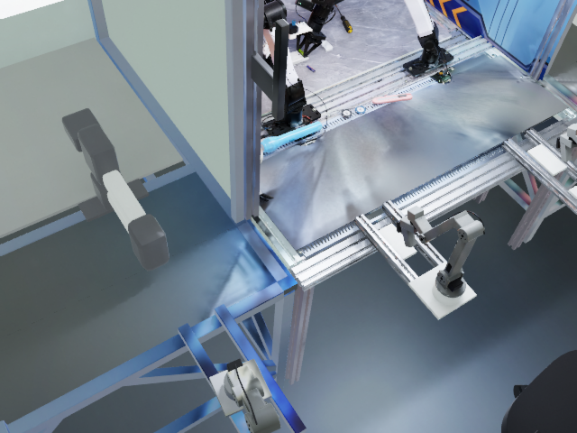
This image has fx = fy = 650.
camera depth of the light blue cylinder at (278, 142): 211 cm.
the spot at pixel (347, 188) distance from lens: 205 cm.
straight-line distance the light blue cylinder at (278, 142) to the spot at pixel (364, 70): 53 cm.
